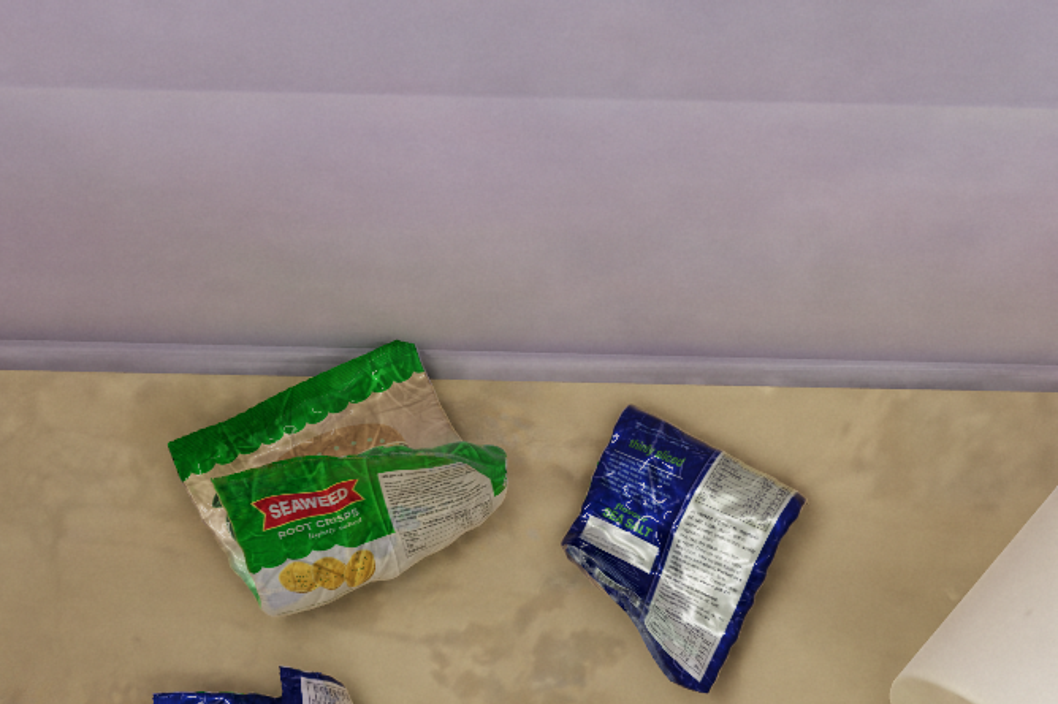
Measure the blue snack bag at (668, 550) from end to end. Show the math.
Actual size ≈ 13.0 cm
Edge pixels: (581, 505), (755, 595)
Apparent size = √((755 - 581)² + (595 - 505)²) = 196 px
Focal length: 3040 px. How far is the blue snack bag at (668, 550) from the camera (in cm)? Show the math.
Depth = focal length × actual size / apparent size = 3040 × 13.0 / 196 = 201.6 cm
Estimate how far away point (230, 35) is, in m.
1.609
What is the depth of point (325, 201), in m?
1.816
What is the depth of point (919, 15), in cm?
155.6
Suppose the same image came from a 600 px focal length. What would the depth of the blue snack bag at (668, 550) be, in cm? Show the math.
Depth = focal length × actual size / apparent size = 600 × 13.0 / 196 = 39.8 cm
